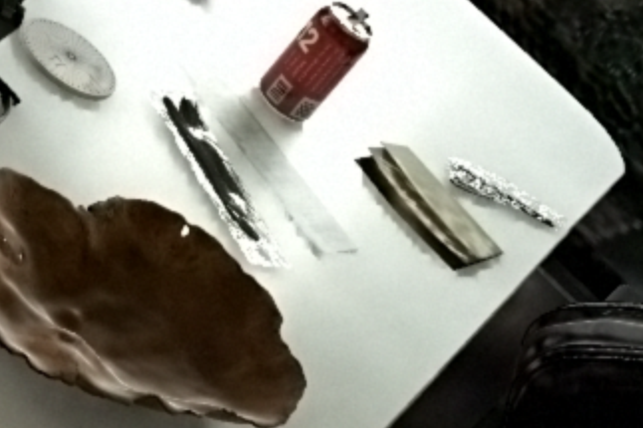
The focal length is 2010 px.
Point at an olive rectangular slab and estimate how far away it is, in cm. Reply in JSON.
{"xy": [407, 186], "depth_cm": 212.3}
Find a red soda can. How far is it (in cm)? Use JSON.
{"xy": [319, 38], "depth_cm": 203.8}
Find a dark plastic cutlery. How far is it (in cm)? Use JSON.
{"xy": [229, 196], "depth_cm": 184.0}
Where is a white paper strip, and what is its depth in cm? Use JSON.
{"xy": [263, 152], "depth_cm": 198.0}
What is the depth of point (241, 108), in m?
2.024
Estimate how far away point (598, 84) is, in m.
3.277
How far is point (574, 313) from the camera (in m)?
2.348
